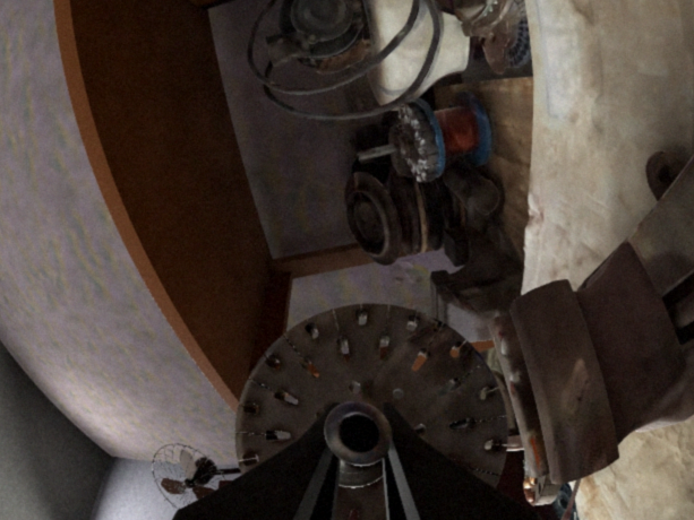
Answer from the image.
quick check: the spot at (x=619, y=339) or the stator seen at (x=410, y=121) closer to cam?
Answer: The spot at (x=619, y=339)
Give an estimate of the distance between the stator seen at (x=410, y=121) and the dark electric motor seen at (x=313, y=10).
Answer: 247 millimeters
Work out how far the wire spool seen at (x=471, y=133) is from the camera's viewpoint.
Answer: 494 millimeters
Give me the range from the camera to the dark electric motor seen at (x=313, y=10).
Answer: 367 millimeters
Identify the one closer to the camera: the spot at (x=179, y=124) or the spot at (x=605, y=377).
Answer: The spot at (x=605, y=377)
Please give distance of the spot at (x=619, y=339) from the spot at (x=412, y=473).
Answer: 158 millimeters
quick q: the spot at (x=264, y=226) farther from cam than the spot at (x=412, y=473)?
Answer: Yes
